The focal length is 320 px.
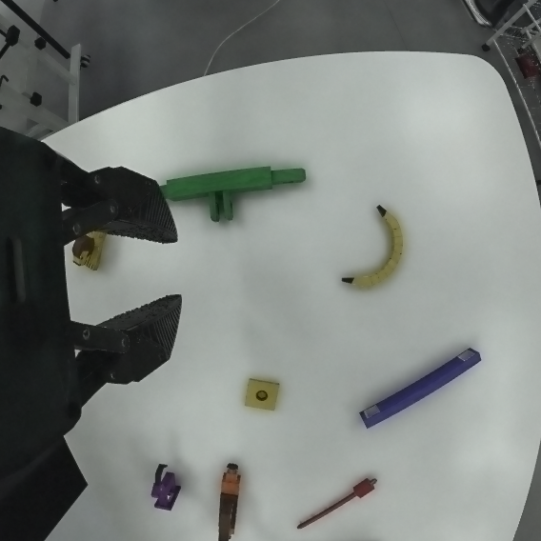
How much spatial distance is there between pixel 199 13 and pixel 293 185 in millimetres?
1293

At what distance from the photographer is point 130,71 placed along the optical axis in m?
1.02

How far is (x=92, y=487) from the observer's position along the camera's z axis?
0.29 meters

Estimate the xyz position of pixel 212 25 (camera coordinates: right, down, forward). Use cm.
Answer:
(-24.5, -100.1, 100.7)

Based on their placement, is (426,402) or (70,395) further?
(426,402)

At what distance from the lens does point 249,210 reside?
0.27 meters

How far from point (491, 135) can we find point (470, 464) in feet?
1.24

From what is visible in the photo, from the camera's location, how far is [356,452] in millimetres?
277

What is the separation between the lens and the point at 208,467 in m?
0.28

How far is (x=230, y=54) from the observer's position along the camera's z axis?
1014mm

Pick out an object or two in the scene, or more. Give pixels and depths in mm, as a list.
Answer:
- green beam [256, 180]: 247 mm
- purple toy animal [164, 486]: 255 mm
- rod [368, 484]: 266 mm
- yellow curved toy [399, 248]: 256 mm

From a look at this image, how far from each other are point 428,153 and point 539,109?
151.8cm

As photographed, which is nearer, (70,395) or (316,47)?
(70,395)

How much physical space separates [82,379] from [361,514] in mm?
352

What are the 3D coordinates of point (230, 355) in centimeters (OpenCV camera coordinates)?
(-3.7, 7.6, 27.4)

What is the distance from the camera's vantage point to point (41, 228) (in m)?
0.07

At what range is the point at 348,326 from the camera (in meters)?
0.27

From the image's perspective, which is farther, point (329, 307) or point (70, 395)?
point (329, 307)
